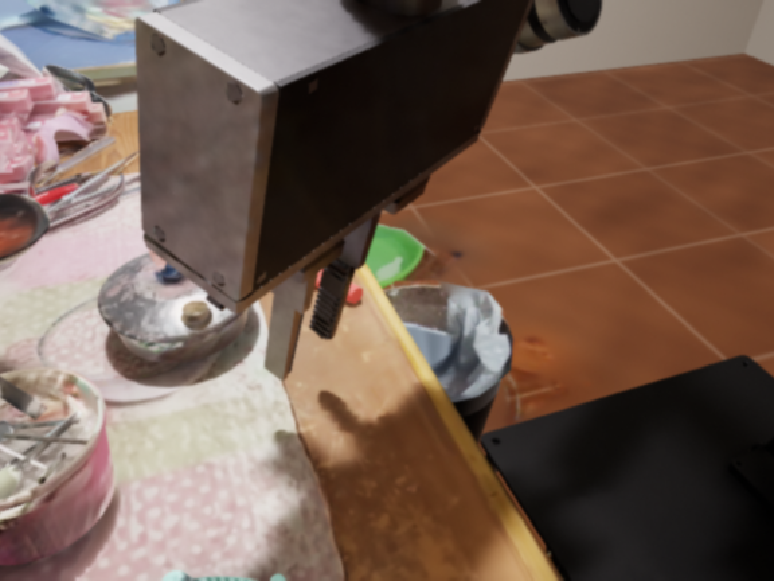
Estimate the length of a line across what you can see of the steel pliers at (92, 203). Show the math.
Real span ≈ 7.0 cm
Endpoints: (54, 231), (124, 182)
Apparent span = √((124 − 54)² + (231 − 182)²) = 85 px
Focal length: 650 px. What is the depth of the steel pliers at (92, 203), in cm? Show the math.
Depth = focal length × real span / apparent span = 650 × 7.0 / 85 = 53.5 cm
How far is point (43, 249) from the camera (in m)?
0.468
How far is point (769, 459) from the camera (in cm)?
89.0
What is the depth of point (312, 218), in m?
0.205
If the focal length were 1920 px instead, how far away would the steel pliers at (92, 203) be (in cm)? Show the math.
Depth = focal length × real span / apparent span = 1920 × 7.0 / 85 = 158.1 cm
